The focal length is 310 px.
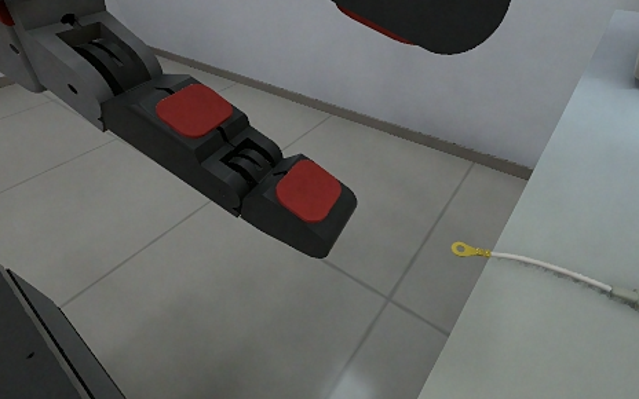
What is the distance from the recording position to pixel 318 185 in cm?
17.0

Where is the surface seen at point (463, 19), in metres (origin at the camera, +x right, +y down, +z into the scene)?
(0.034, -0.042, 0.066)

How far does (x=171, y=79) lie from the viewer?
0.185 metres

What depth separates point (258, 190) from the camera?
0.168 meters

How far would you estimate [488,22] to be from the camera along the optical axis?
2.49 inches

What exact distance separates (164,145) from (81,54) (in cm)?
6.6

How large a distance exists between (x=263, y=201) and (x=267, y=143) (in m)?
0.042

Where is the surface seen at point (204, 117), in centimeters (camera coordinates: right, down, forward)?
(-5.6, -4.5, 16.9)

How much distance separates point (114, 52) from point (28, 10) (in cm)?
3.4

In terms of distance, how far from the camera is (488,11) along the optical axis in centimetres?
6.2

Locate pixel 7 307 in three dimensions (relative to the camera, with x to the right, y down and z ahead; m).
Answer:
(-0.476, 0.163, 0.567)

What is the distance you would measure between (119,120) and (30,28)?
53 mm

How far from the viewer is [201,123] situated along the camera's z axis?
167 millimetres

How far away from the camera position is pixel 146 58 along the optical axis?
0.187 metres

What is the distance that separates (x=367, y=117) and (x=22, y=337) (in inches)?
55.08

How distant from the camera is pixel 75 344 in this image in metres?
0.617

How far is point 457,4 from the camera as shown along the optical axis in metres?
0.064
